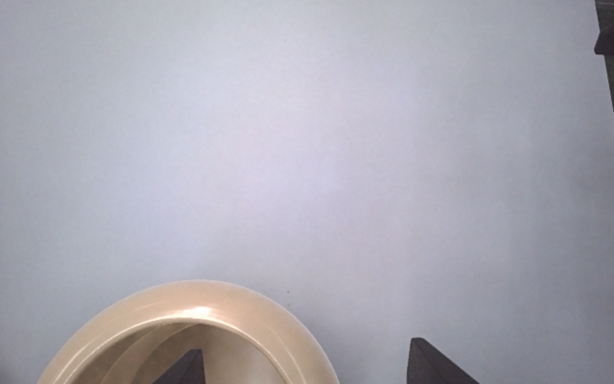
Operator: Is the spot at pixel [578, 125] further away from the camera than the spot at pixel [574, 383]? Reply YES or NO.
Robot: YES
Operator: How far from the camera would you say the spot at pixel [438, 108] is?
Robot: It's 0.269 meters away.
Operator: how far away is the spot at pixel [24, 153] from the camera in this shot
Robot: It's about 0.259 meters away.
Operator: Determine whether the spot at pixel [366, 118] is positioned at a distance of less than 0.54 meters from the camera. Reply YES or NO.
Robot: YES
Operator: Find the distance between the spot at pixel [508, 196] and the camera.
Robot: The depth is 0.250 meters.
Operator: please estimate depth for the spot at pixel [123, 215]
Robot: 0.246 meters, roughly.
